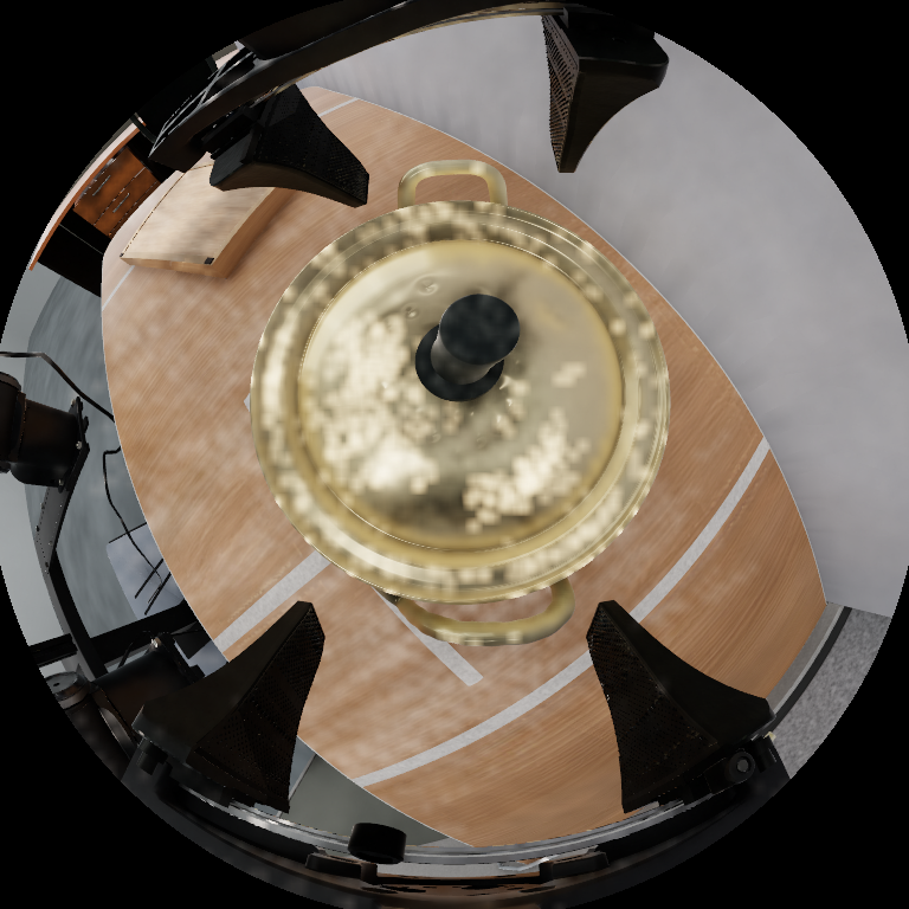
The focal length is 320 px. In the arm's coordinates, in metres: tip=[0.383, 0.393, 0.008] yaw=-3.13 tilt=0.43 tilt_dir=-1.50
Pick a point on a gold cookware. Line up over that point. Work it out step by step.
Gold cookware: pixel (510, 389)
Where the gripper would land: (456, 622)
Offset right in the image ≈ 0.018 m
Offset up in the image ≈ 0.082 m
Image right, in the arm's axes = (cos(yaw), sin(yaw)) = (cos(-3.13), sin(-3.13)) = (-1.000, -0.012)
Image up, in the arm's axes = (-sin(yaw), cos(yaw)) = (0.012, -1.000)
Move = offset right * image right + offset up * image up = 0.018 * (-1.000, -0.012) + 0.082 * (0.012, -1.000) = (-0.017, -0.082) m
Goal = tip + move = (0.383, 0.393) + (-0.017, -0.082) = (0.366, 0.311) m
Distance to move = sqrt((-0.017)^2 + (-0.082)^2) = 0.084 m
Lined up already (within 0.02 m)? 0.084 >= 0.02, so no
